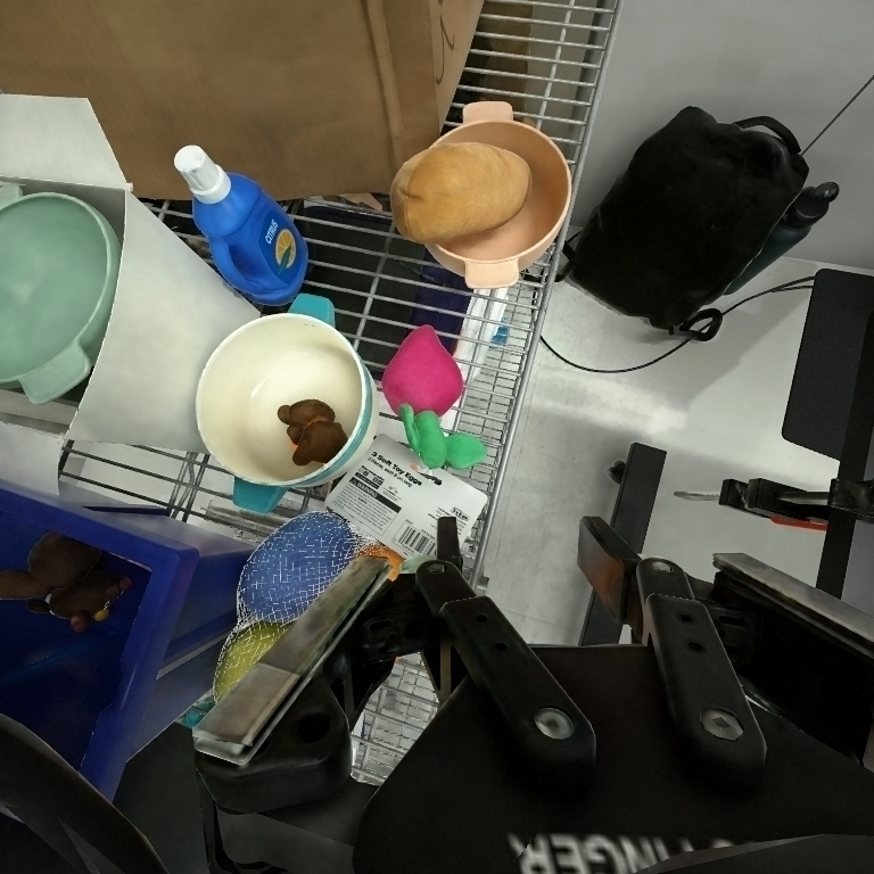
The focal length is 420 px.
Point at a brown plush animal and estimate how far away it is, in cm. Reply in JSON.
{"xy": [80, 575], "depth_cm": 30.1}
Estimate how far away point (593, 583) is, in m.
0.148
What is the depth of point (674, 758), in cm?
6.5
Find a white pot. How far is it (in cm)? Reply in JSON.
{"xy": [248, 368], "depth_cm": 34.2}
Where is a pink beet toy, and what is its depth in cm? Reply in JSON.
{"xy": [423, 379], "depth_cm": 30.1}
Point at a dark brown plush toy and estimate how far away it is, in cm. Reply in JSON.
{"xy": [305, 414], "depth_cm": 31.8}
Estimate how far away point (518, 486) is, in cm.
104.6
